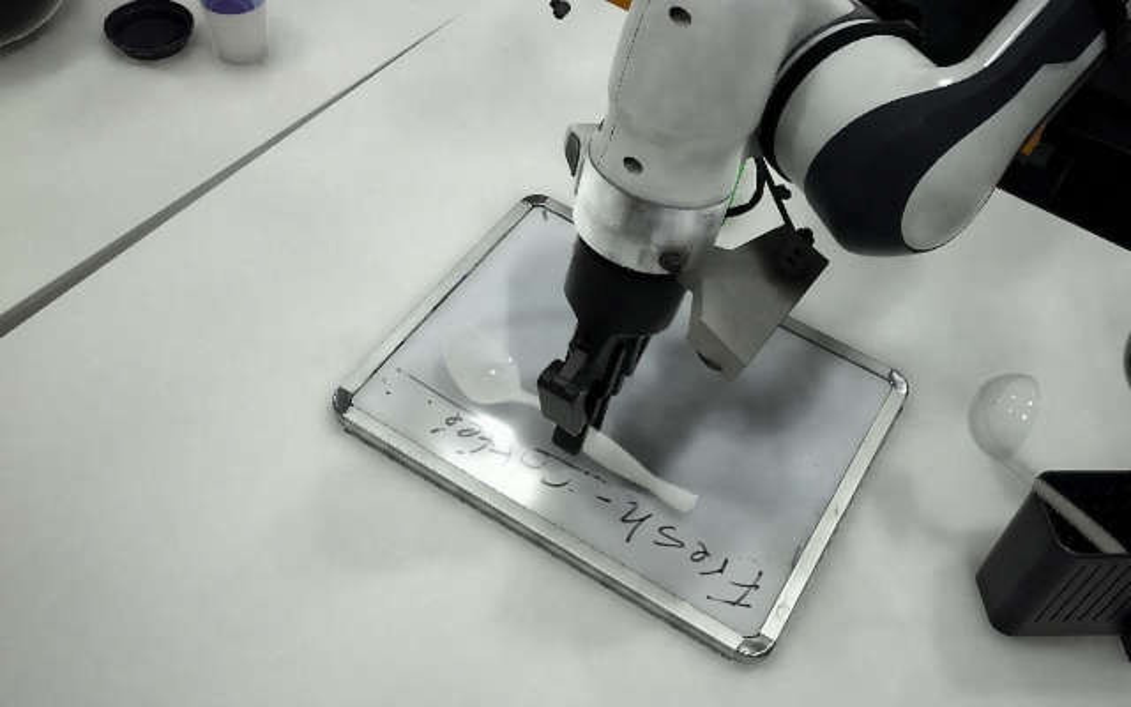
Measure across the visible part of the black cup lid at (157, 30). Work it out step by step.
True size ≈ 8.2 cm
Edges: (104, 30), (193, 30)
Size in the image = 193 - 104 = 89 px
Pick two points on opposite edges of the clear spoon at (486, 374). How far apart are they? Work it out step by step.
True size ≈ 6.9 cm
Edges: (452, 323), (505, 402)
Size in the image = sqrt((505 - 452)^2 + (402 - 323)^2) = 95 px
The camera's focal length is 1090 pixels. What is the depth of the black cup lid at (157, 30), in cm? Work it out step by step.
Distance from the camera = focal length * true size / size in the image = 1090 * 8.2 / 89 = 100.4 cm
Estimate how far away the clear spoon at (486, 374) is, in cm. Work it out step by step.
Distance from the camera = focal length * true size / size in the image = 1090 * 6.9 / 95 = 79.2 cm
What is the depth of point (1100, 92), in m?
1.040
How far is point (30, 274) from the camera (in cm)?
86.3
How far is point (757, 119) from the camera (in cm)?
58.6
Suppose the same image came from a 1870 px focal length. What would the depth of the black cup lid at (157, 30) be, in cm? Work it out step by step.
Distance from the camera = focal length * true size / size in the image = 1870 * 8.2 / 89 = 172.3 cm
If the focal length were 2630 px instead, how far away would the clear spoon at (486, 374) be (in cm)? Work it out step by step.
Distance from the camera = focal length * true size / size in the image = 2630 * 6.9 / 95 = 191.0 cm
